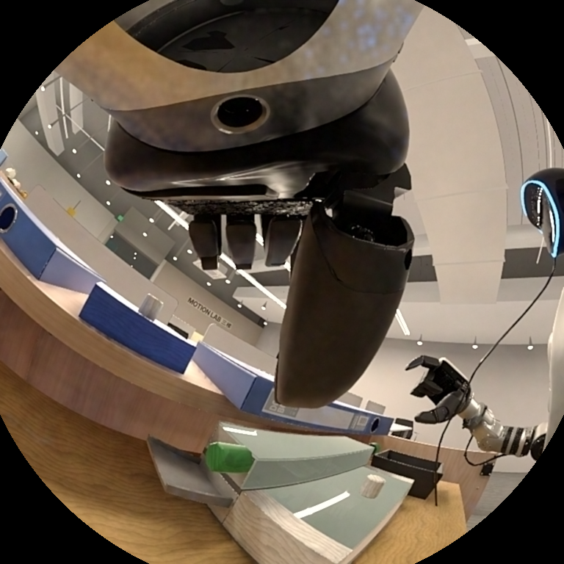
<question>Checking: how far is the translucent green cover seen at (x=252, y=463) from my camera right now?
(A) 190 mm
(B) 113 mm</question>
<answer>B</answer>
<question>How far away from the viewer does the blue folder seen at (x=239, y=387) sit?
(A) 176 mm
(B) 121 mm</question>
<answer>A</answer>
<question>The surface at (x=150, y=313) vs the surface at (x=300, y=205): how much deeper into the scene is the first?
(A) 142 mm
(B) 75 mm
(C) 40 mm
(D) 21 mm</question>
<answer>B</answer>
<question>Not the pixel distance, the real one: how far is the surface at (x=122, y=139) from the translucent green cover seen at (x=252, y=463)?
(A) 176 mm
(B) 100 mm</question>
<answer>A</answer>
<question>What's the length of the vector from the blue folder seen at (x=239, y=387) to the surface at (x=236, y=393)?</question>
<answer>6 mm.</answer>
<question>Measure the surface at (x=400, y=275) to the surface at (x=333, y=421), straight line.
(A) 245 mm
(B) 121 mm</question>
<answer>A</answer>
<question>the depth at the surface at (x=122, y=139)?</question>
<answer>24 mm.</answer>
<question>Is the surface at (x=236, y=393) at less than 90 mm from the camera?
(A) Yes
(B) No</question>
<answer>B</answer>
